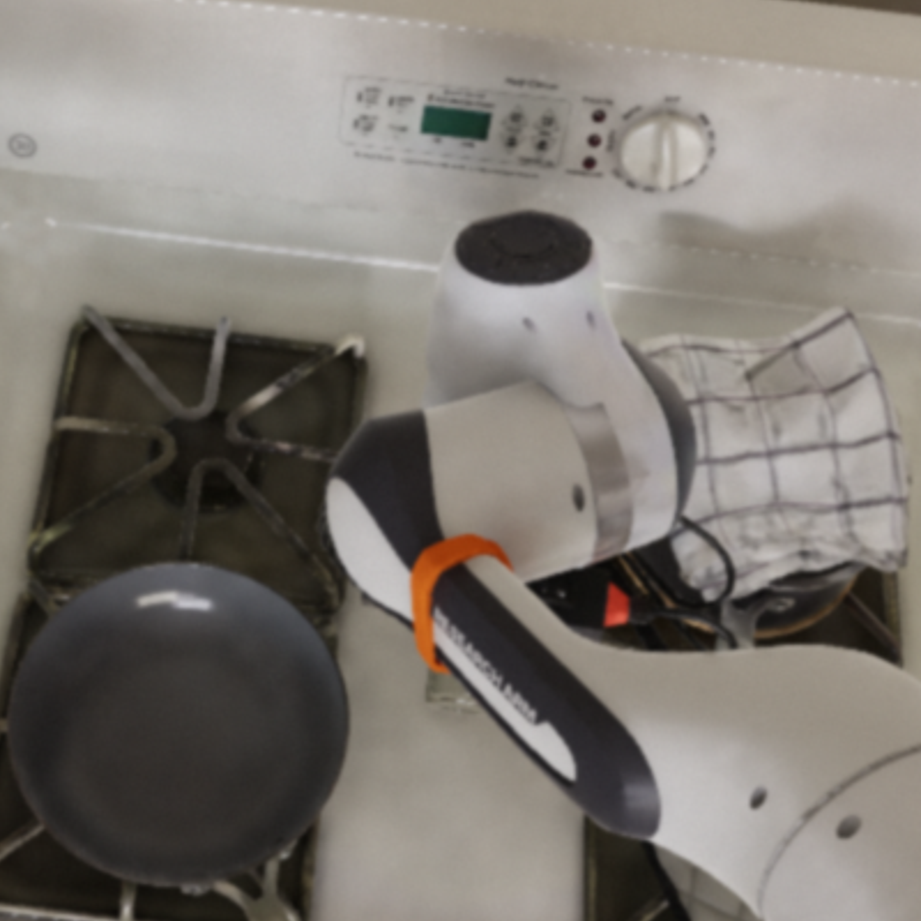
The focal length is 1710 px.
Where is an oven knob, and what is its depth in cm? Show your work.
Position in the image: (675, 155)
Edges: (626, 170), (701, 132)
Size in the image = √((701 − 626)² + (170 − 132)²) = 84 px
Actual size ≈ 5.4 cm
Depth = focal length × actual size ÷ size in the image = 1710 × 5.4 ÷ 84 = 109.9 cm
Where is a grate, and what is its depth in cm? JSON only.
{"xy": [63, 526], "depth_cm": 113.5}
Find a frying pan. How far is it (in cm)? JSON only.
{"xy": [187, 763], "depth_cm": 106.1}
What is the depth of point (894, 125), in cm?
109.4
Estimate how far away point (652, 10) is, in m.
1.080
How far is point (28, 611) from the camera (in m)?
1.148
